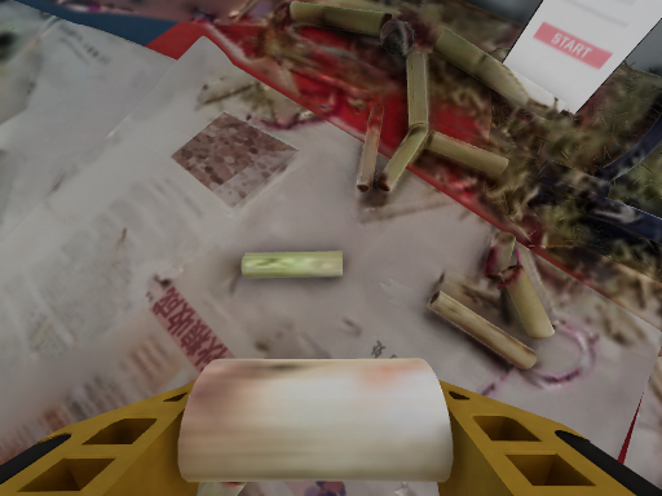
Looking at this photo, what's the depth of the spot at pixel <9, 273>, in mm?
185 mm
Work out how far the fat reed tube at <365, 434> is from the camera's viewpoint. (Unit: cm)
6.0 cm
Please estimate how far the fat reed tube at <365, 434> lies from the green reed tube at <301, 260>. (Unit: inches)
4.5 in
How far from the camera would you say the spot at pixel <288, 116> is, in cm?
21.9 cm
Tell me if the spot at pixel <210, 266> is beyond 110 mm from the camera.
yep
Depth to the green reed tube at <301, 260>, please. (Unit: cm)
16.5 cm
